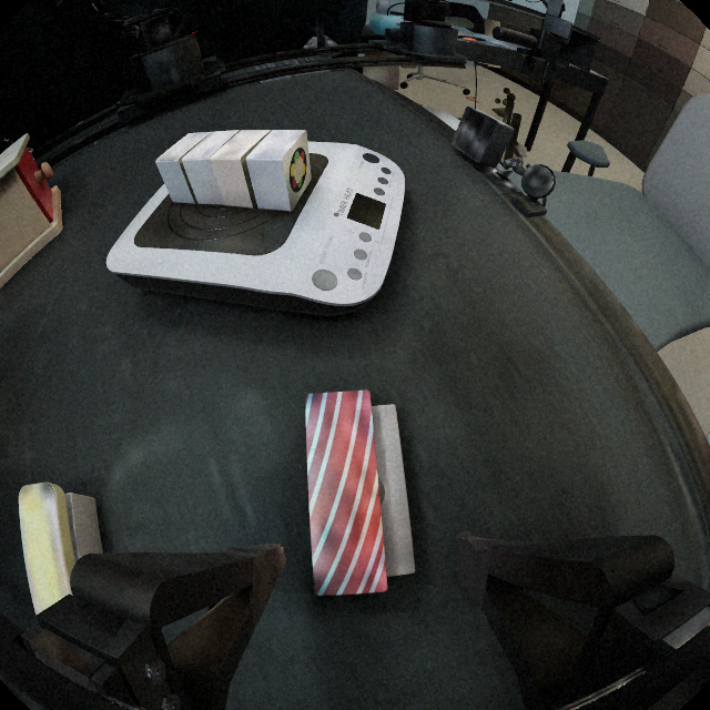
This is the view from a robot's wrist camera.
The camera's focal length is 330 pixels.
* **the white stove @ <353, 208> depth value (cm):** 18.7
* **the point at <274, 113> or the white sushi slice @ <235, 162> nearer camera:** white sushi slice @ <235, 162>
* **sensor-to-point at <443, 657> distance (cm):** 10.4
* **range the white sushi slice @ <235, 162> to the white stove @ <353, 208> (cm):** 7.5
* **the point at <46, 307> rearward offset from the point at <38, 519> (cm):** 10.2
